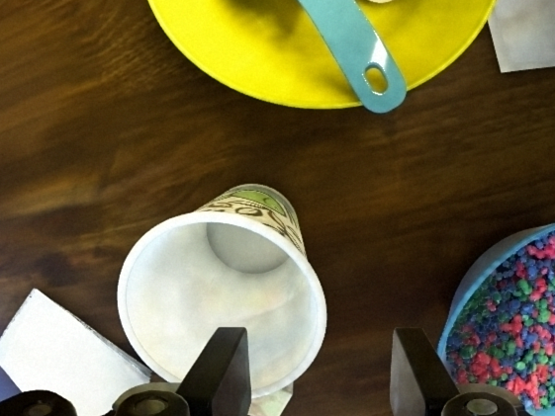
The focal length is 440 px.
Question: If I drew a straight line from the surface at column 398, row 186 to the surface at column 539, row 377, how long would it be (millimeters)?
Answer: 175 millimetres

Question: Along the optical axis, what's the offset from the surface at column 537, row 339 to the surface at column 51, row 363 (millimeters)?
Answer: 68 millimetres

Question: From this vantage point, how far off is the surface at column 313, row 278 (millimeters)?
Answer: 164 millimetres

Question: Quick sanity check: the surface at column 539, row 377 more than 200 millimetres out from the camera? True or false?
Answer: True

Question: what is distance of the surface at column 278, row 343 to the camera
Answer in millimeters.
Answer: 206 millimetres

